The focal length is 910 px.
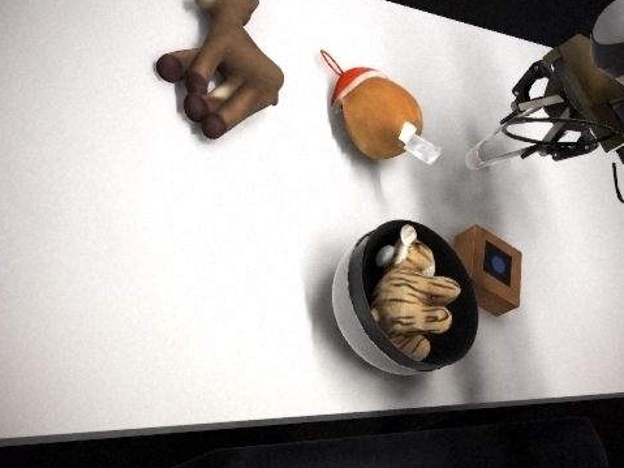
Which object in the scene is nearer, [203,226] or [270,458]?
[270,458]

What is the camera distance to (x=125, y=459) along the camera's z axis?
162.2cm

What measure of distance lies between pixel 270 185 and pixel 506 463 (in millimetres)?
417

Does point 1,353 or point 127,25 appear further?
point 127,25

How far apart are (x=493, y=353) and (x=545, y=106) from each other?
34.2cm

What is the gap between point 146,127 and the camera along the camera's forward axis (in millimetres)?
989

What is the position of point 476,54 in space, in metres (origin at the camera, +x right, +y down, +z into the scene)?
(0.261, -0.286, 1.435)

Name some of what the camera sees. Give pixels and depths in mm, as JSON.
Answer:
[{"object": "tiger", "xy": [412, 277], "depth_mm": 1002}]

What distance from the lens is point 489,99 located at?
1404mm

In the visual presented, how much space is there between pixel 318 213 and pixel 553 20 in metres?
1.141

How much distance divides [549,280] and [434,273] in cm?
29.6

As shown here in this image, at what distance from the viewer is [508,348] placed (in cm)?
119.5

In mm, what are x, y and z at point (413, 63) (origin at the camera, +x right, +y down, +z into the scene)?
(149, -251, 1326)

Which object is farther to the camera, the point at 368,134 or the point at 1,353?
the point at 368,134

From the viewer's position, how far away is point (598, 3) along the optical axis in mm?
1886

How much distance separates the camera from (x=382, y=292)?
1.003 metres

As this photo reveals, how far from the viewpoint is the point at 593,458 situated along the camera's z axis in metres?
1.120

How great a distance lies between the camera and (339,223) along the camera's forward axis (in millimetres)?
1104
